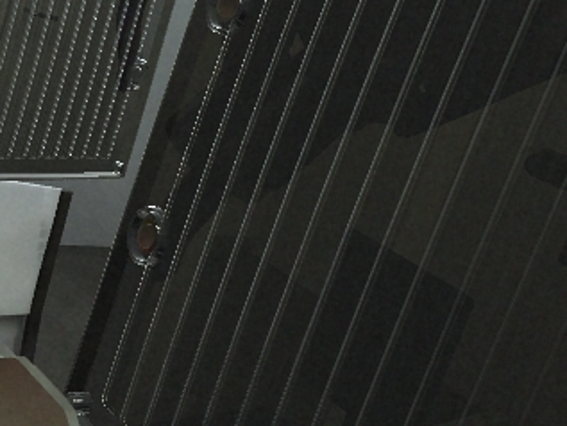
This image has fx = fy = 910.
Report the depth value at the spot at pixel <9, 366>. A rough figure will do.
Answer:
approx. 1 foot
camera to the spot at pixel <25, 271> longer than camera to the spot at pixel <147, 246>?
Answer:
yep
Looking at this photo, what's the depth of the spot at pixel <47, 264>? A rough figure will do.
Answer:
approx. 6 feet
